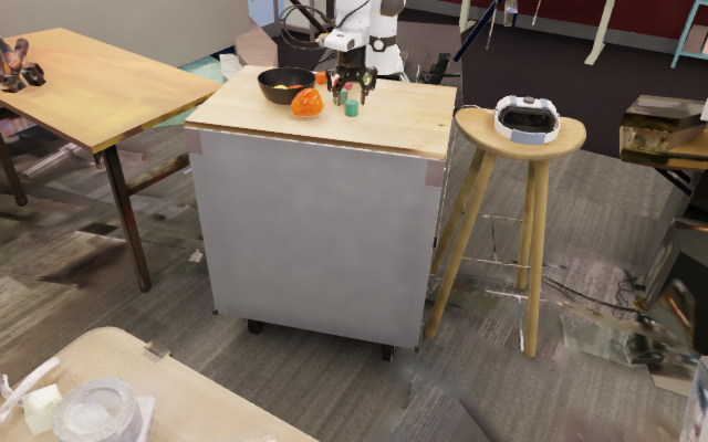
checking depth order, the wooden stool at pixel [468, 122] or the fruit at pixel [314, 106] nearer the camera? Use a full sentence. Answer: Of the two, the wooden stool at pixel [468, 122] and the fruit at pixel [314, 106], the one nearest the camera is the fruit.
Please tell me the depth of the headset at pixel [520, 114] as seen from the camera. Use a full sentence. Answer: The camera sees the headset at pixel [520, 114] at a depth of 168 cm.
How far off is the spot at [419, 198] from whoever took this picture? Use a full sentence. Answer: The spot at [419, 198] has a depth from the camera of 143 cm.
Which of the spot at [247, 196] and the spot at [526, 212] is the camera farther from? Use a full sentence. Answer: Seen from the camera, of the spot at [247, 196] and the spot at [526, 212] the further one is the spot at [526, 212].
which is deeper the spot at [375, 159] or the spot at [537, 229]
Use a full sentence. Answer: Seen from the camera, of the spot at [375, 159] and the spot at [537, 229] the further one is the spot at [537, 229].
